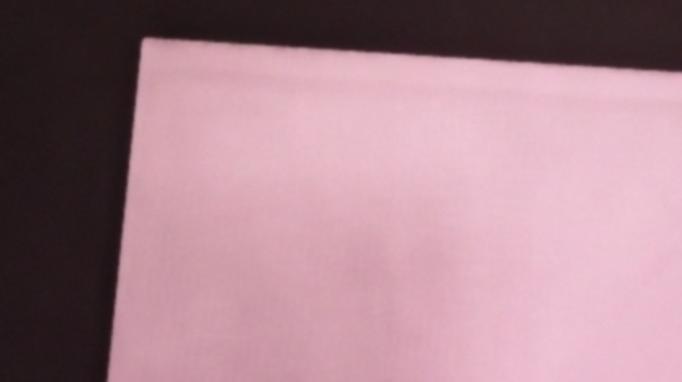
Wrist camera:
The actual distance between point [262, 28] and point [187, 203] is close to 4.4 cm.
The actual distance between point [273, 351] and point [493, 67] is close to 7.7 cm.
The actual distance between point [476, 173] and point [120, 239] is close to 7.8 cm.
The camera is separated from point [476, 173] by 20.6 cm.
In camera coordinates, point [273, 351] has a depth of 20.1 cm.
